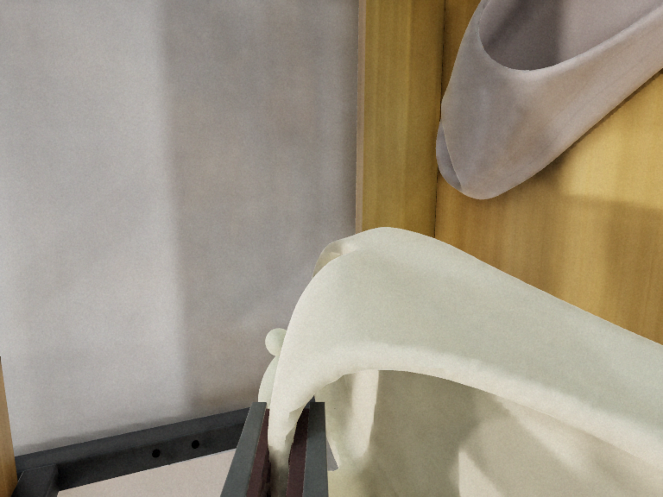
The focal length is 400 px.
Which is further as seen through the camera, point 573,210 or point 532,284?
point 532,284

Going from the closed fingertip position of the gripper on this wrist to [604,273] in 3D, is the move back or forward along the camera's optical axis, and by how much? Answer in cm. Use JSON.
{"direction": "forward", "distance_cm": 14.0}

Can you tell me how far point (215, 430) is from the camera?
14.30 inches

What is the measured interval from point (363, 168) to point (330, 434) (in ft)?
0.782

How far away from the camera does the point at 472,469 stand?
0.348 ft

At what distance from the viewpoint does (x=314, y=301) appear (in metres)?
0.108

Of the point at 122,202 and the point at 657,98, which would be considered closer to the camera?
the point at 657,98

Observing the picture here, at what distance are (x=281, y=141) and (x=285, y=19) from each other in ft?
0.353

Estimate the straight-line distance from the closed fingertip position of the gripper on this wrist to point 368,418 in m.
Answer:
0.073

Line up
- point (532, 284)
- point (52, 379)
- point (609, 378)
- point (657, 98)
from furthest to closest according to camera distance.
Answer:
1. point (52, 379)
2. point (532, 284)
3. point (657, 98)
4. point (609, 378)

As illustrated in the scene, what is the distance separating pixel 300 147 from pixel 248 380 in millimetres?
238

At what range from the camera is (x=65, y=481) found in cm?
32.3

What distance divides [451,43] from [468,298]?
32.1 centimetres

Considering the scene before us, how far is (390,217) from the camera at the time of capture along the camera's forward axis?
1.226ft

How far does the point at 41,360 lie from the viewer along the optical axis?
0.339 m

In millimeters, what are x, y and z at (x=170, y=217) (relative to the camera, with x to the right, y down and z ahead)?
(-142, -27, 357)

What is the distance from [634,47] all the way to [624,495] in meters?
0.202

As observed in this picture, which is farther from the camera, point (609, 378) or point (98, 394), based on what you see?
point (98, 394)

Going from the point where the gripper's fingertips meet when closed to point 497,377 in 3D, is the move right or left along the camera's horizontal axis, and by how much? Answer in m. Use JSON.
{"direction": "right", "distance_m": 0.040}

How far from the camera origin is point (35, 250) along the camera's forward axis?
325mm

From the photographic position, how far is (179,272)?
367 millimetres

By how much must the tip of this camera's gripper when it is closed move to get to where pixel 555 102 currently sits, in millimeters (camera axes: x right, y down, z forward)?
(132, -125, 124)

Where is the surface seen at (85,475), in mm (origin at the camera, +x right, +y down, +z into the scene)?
(-200, 185, 329)

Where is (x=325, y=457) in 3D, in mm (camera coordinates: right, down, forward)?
(-1, 41, 79)

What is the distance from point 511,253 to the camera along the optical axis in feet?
0.993

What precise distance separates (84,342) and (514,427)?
364 millimetres

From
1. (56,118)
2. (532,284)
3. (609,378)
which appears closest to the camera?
(609,378)
